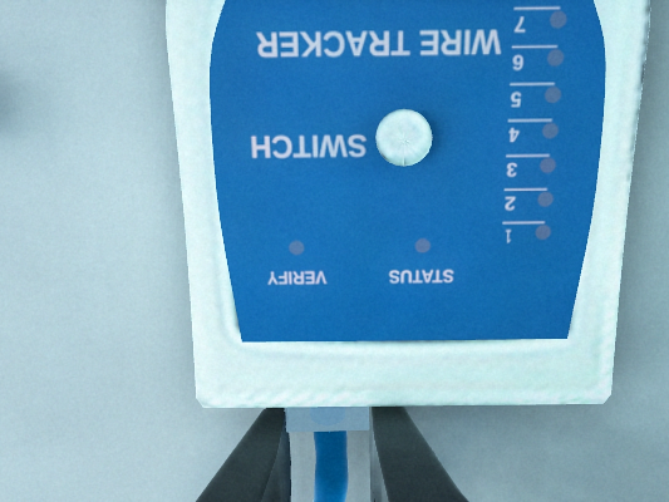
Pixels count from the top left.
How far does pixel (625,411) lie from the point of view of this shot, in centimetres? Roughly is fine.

Maybe 13 cm.

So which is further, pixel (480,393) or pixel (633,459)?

The more distant is pixel (633,459).

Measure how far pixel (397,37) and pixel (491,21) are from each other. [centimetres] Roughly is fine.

Straight line: 1 cm.

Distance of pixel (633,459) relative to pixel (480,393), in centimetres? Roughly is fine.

About 5 cm, straight-line.

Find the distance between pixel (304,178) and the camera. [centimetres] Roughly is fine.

That's 9 cm.

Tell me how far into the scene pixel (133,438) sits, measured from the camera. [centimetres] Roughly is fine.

It's about 13 cm away.

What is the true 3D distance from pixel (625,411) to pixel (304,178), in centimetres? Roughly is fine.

7 cm

